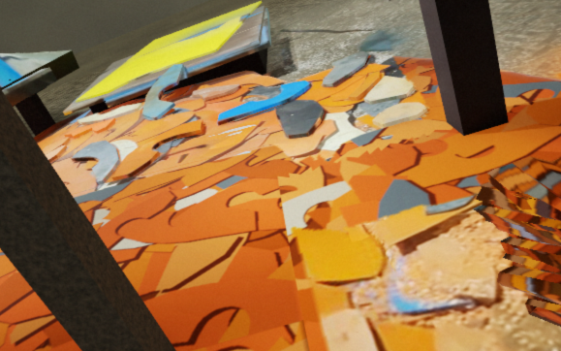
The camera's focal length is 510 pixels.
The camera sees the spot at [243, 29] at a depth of 103.8 cm.
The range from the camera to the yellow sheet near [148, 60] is 109.5 cm.
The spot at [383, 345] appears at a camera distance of 29.3 cm.
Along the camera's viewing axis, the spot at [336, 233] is 39.5 cm out.
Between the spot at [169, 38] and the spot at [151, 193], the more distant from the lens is the spot at [169, 38].
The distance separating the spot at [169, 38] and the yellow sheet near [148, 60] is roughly 18.5 cm.
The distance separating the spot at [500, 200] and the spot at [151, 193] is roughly 35.7 cm.
